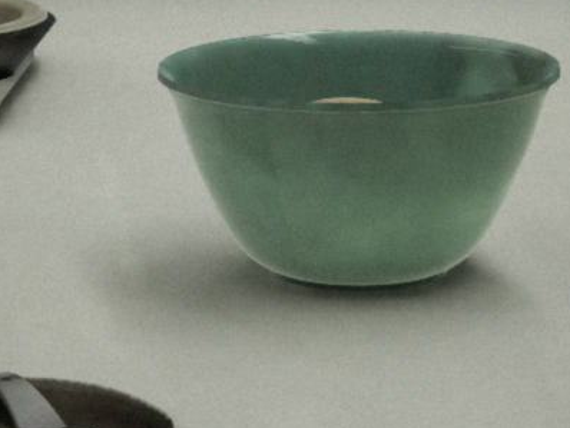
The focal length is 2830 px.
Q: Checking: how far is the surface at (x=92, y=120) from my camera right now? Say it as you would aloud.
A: One hundred fifty-one centimetres.
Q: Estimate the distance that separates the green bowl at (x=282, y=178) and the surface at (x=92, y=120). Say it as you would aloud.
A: Forty centimetres.
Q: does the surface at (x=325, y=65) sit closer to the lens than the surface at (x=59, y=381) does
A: No.
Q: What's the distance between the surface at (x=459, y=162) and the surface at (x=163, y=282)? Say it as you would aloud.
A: Fourteen centimetres.
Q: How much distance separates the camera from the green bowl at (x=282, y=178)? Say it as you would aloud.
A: One hundred thirteen centimetres.
